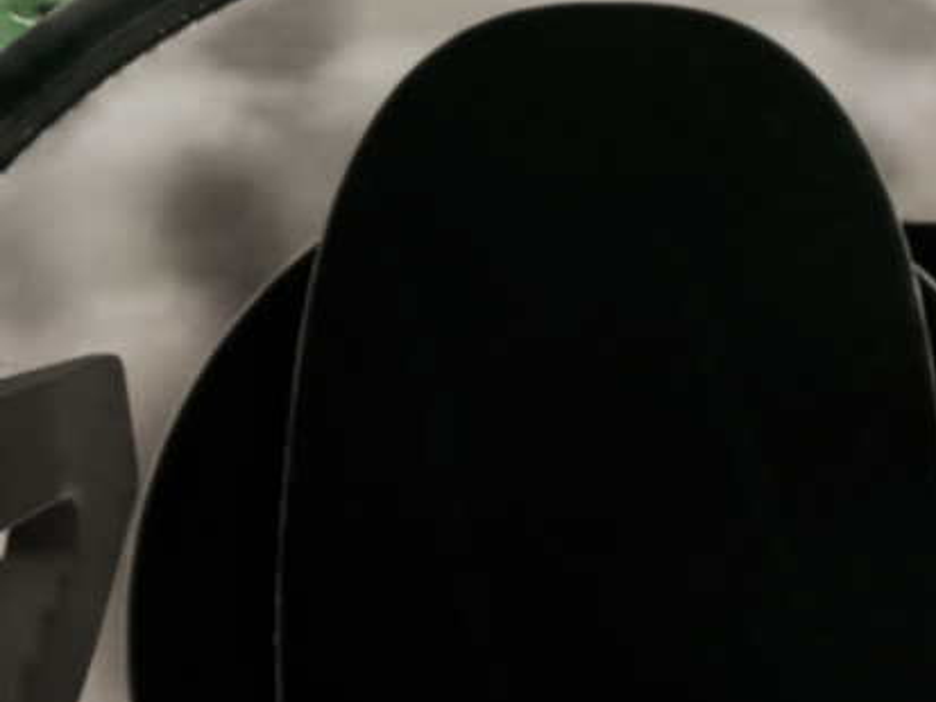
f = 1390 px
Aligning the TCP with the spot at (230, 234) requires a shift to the left.
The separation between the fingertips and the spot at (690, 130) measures 1in.
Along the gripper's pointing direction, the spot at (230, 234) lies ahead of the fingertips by 2in.
